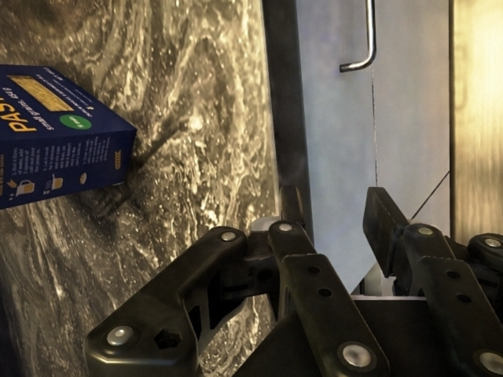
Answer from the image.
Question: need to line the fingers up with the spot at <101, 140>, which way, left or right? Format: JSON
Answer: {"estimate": "left"}

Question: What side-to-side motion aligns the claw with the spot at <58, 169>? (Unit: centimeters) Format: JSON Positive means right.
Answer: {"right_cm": -15.2}

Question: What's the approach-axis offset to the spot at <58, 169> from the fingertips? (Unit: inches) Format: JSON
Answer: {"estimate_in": 2.1}

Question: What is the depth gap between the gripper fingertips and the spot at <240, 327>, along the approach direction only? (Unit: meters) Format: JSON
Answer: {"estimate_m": 0.032}

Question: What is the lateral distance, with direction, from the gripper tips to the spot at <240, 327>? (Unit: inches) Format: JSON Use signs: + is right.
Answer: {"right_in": -1.7}

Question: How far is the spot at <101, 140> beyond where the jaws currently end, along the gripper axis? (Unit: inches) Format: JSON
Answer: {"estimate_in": 2.9}

